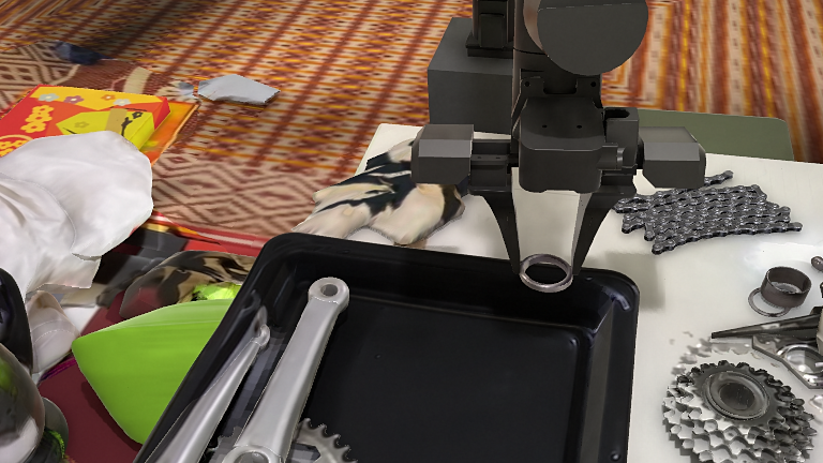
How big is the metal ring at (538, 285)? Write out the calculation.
Actual span ≈ 3.6 cm
Edges: (520, 273), (571, 273)
Span in pixels = 571 - 520 = 51 px
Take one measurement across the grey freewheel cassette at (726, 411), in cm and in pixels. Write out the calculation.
Actual span ≈ 8.4 cm
Edges: (668, 411), (803, 411)
Span in pixels = 803 - 668 = 135 px
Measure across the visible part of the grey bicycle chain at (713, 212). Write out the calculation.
Actual span ≈ 13.9 cm
Edges: (621, 228), (773, 203)
Span in pixels = sqrt((773 - 621)^2 + (228 - 203)^2) = 154 px
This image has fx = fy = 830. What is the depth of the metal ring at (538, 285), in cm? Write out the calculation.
Depth = focal length * actual span / span in pixels = 830 * 3.6 / 51 = 58.6 cm
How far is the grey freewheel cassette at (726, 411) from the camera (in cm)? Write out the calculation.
Depth = focal length * actual span / span in pixels = 830 * 8.4 / 135 = 51.6 cm
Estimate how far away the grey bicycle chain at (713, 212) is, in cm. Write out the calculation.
Depth = focal length * actual span / span in pixels = 830 * 13.9 / 154 = 74.9 cm
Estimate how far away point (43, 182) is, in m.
1.12
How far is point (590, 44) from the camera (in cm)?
43.1
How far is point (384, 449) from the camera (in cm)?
55.6
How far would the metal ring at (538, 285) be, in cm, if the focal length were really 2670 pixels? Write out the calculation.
Depth = focal length * actual span / span in pixels = 2670 * 3.6 / 51 = 188.5 cm
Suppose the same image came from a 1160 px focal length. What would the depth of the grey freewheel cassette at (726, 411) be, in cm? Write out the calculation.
Depth = focal length * actual span / span in pixels = 1160 * 8.4 / 135 = 72.2 cm
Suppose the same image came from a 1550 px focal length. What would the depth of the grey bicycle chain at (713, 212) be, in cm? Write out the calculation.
Depth = focal length * actual span / span in pixels = 1550 * 13.9 / 154 = 139.9 cm
